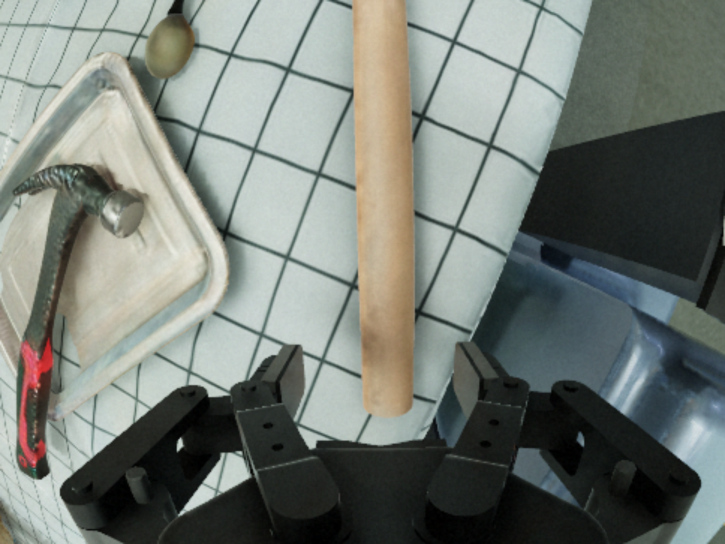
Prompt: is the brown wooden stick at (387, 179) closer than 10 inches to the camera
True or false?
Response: True.

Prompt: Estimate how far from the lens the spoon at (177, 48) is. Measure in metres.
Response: 0.17

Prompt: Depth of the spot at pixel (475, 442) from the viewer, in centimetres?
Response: 7

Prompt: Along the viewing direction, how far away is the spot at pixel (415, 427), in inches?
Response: 8

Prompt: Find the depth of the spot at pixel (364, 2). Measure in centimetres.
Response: 15

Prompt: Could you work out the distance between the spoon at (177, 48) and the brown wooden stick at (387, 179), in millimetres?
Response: 143

